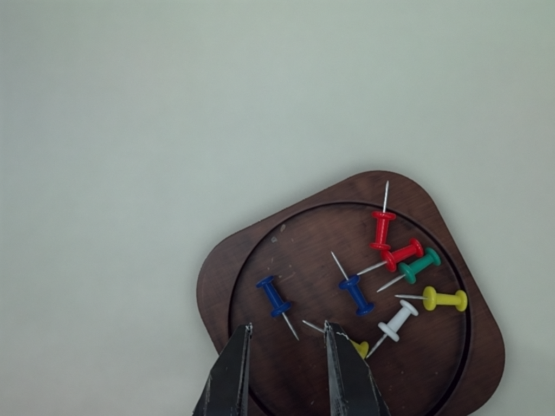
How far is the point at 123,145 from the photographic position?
0.15 m

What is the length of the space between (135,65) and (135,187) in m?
0.05

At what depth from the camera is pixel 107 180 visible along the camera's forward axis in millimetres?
151

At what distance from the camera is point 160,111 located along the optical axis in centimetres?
15.2

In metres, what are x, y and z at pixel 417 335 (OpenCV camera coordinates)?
(0.049, 0.044, 0.135)

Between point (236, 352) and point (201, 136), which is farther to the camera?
point (201, 136)

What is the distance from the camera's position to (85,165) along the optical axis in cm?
15.1

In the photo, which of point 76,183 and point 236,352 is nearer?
point 236,352

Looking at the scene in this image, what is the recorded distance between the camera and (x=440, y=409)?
13.0cm

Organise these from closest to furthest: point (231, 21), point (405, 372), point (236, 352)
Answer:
1. point (236, 352)
2. point (405, 372)
3. point (231, 21)

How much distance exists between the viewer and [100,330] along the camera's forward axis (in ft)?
0.48

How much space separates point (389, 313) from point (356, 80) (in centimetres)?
8.9

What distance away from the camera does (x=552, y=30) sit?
15.3 centimetres

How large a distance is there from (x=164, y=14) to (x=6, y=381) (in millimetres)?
154

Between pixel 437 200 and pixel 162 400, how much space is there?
0.423 ft

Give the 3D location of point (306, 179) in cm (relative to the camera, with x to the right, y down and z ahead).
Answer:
(1.1, -1.1, 15.0)

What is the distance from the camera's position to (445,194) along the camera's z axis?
150mm
